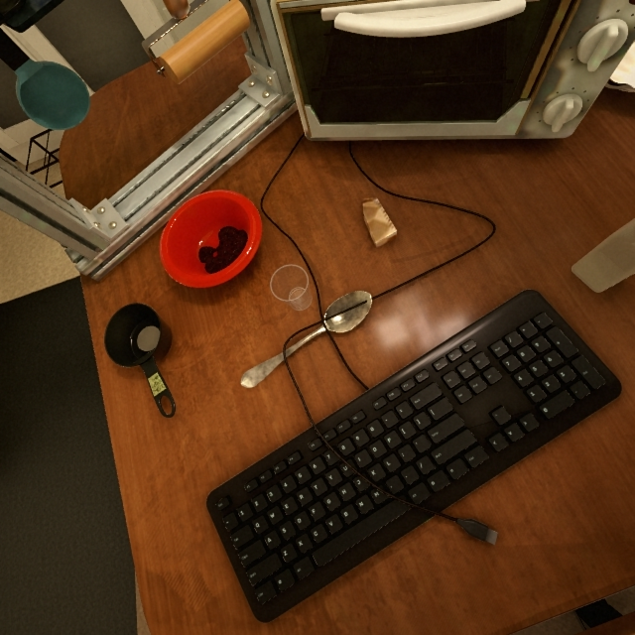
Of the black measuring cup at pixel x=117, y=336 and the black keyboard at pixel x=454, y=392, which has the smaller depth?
The black keyboard
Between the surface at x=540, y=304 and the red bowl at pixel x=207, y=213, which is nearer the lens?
The surface at x=540, y=304
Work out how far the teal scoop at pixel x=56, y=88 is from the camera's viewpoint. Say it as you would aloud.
Three hundred eighty-five millimetres
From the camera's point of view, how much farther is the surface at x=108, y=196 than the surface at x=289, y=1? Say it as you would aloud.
Two hundred forty-seven millimetres
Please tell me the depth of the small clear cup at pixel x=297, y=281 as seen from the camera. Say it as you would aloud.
Four hundred thirty millimetres
